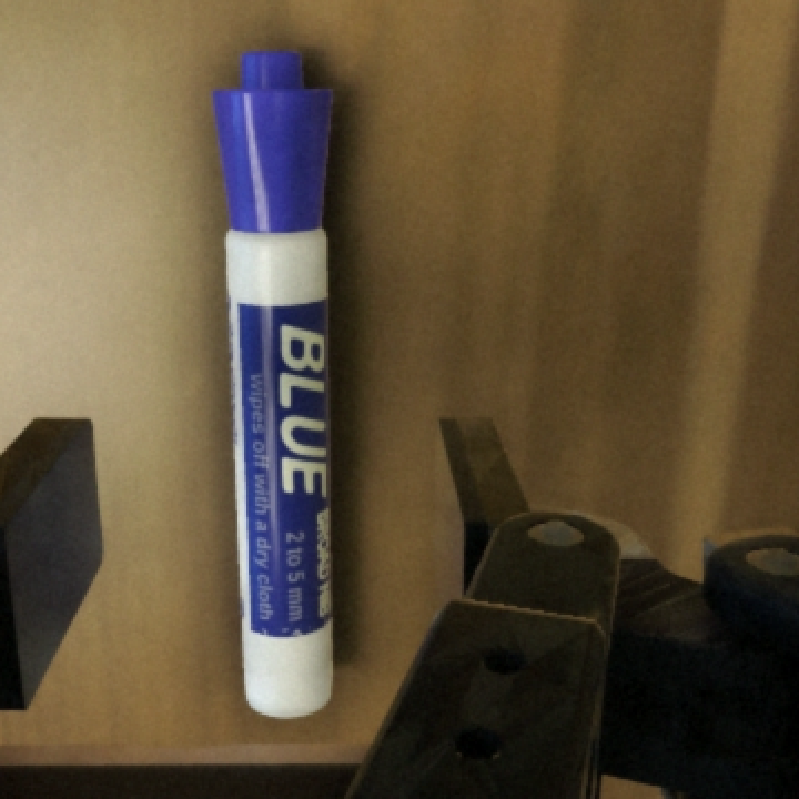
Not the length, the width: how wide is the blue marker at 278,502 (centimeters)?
1.7 centimeters
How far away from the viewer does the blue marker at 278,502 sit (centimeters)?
17.6 centimeters
